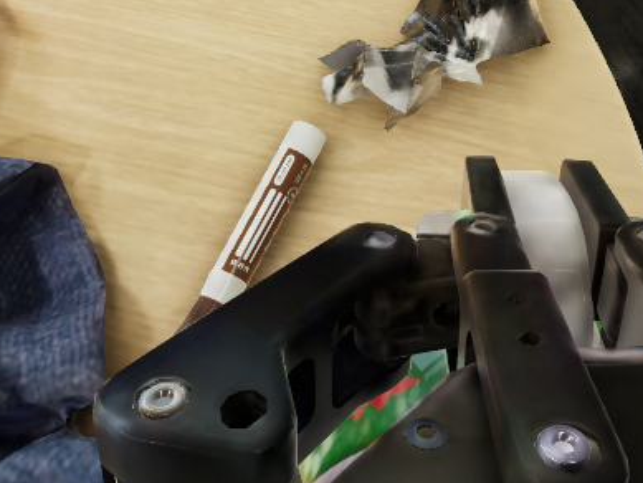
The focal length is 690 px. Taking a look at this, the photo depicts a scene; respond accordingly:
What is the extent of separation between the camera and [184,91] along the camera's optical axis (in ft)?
1.18

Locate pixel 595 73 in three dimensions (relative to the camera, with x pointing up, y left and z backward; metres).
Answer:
(0.088, -0.145, -0.344)

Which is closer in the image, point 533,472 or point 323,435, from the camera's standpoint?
point 533,472

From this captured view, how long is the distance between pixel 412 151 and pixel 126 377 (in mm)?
266

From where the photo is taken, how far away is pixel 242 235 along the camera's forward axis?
314 mm

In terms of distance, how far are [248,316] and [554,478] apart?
48 millimetres

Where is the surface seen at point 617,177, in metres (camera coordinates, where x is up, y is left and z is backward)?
(0.031, -0.145, -0.325)

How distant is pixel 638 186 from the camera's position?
12.72 inches

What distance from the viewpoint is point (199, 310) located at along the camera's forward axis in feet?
1.00

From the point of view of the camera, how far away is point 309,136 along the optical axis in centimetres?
32.7

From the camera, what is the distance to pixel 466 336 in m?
0.10

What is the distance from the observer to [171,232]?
337mm

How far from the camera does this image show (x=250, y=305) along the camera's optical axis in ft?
0.34

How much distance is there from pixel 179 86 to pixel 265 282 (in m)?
0.28

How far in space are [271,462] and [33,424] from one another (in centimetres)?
25.9

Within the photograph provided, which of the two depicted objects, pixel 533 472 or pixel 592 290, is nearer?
pixel 533 472

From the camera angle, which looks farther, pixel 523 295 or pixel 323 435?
pixel 323 435

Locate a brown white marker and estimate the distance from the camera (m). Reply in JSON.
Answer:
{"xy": [258, 219], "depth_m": 0.316}
